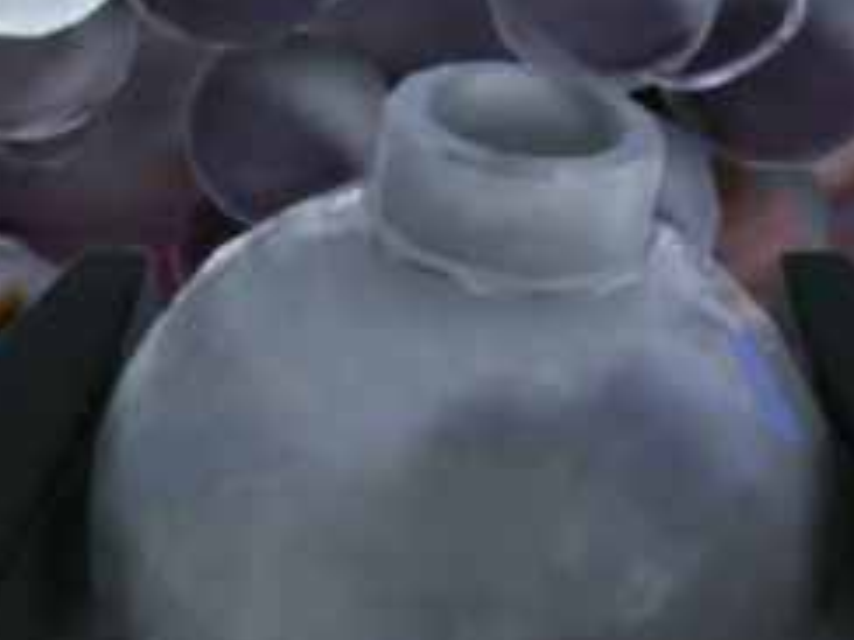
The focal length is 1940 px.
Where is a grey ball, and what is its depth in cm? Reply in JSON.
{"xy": [449, 487], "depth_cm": 8.4}
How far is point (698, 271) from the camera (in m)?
0.096
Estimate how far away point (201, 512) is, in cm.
8.8
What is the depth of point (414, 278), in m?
0.089
